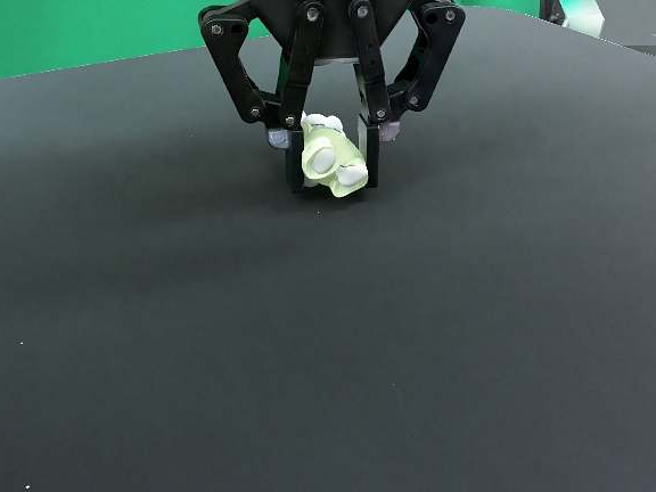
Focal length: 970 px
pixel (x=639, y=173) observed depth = 22.3 inches.
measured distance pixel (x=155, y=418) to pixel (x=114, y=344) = 2.2 inches.
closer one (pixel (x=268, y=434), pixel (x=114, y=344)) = Pixel (x=268, y=434).
